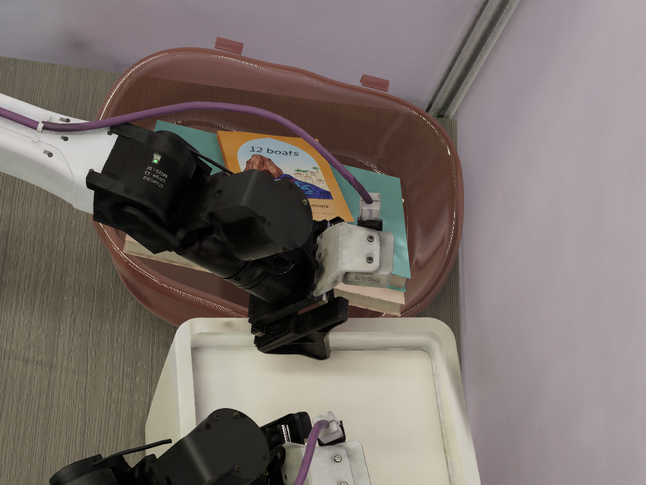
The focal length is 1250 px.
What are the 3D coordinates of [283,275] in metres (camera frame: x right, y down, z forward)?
(-0.034, 0.028, 1.068)

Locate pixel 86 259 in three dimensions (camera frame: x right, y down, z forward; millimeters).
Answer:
(-275, 20, 1444)

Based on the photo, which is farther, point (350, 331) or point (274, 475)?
point (350, 331)

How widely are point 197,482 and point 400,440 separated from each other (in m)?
0.337

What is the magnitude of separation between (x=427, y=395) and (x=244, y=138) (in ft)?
1.515

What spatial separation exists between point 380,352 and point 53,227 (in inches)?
18.13

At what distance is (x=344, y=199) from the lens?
143.4 centimetres

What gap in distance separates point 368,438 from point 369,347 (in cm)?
9.5

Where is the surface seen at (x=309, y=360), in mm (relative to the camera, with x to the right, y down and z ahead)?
(-13, 113, 1189)

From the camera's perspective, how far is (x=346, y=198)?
147.3 cm

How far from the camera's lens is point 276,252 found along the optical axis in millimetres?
994

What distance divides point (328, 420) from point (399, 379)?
0.908 ft

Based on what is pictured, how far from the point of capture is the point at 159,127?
1504 mm

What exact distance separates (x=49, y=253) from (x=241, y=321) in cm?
37.5

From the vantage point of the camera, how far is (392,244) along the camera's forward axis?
3.428 ft

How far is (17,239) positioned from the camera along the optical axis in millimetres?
1437

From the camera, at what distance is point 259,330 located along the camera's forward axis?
1.105m

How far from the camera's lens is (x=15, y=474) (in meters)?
1.315

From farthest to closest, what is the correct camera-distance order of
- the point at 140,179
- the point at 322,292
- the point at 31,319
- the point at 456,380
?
the point at 31,319 > the point at 456,380 > the point at 322,292 > the point at 140,179

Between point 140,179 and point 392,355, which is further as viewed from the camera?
point 392,355

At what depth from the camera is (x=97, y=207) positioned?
100.7 centimetres

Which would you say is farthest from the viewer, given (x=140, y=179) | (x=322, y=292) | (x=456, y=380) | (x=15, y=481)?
(x=15, y=481)

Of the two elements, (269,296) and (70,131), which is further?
(269,296)
